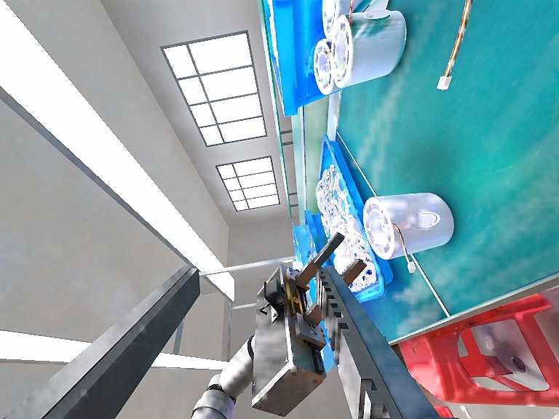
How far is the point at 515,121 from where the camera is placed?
4.43 inches

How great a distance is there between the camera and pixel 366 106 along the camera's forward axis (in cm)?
27.6

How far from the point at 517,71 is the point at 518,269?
0.379 feet

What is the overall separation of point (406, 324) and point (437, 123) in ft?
0.837

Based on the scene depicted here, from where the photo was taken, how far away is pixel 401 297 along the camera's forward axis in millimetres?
271

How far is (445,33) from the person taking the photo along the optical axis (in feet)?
0.476

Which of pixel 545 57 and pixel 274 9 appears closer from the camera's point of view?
pixel 545 57

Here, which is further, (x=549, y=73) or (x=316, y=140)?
(x=316, y=140)

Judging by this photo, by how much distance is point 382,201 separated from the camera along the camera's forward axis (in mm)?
174

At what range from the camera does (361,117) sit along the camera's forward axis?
0.297 meters

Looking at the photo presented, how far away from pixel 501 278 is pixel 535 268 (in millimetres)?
24

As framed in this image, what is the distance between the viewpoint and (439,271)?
192 millimetres

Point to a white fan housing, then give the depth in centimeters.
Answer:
(407,221), 16.1 centimeters

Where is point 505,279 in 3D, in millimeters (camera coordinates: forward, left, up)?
(133, -151, -47)

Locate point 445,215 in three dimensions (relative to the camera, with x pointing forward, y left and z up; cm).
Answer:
(16.3, -13.6, -0.5)

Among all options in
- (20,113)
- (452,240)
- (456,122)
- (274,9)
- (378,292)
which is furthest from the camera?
(20,113)

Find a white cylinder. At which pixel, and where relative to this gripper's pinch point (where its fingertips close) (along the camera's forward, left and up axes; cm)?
[327,74], offset (18.8, -7.3, 21.3)

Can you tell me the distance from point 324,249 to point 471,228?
0.156 metres

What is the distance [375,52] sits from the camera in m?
0.183
